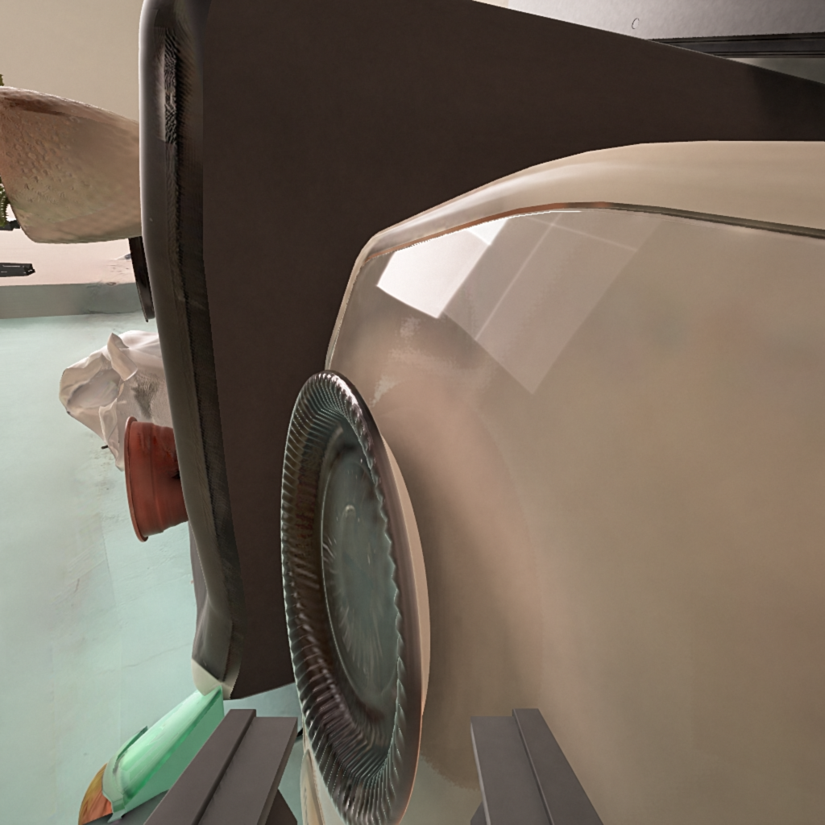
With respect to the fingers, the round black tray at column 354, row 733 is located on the left.
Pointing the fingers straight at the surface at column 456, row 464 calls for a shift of 19 millimetres right and 47 millimetres up.
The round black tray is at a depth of 206 millimetres.
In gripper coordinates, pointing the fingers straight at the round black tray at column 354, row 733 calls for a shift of 20 millimetres left and 77 millimetres down.
